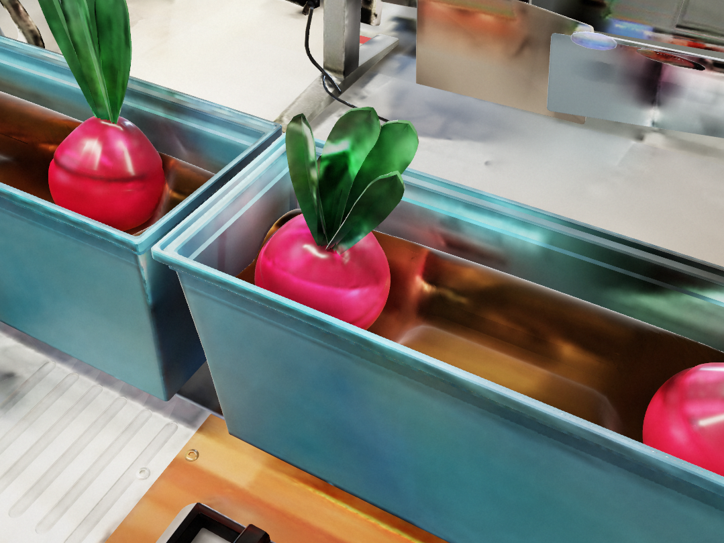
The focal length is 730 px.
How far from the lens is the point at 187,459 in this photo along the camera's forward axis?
0.40m

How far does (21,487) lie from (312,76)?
5.508 ft

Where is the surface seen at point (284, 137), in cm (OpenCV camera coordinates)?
(-3.5, -6.1, 33.3)

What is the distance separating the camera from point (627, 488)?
0.24 metres

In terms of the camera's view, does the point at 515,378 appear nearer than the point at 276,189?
Yes

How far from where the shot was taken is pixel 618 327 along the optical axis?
27.9 centimetres

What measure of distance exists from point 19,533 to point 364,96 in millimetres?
1616

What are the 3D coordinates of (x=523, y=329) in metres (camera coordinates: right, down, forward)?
(0.062, 0.022, 0.284)

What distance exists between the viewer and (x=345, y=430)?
299 mm

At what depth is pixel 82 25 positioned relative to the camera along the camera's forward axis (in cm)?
29.3

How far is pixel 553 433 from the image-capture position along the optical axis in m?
0.24

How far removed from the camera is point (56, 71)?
0.38m

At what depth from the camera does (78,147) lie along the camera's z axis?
32.7 centimetres

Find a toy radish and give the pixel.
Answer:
(349, 167)

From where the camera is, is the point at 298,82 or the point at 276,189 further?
the point at 298,82

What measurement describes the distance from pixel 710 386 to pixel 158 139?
27.2cm

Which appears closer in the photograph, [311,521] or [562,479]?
[562,479]

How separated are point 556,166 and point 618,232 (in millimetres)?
246
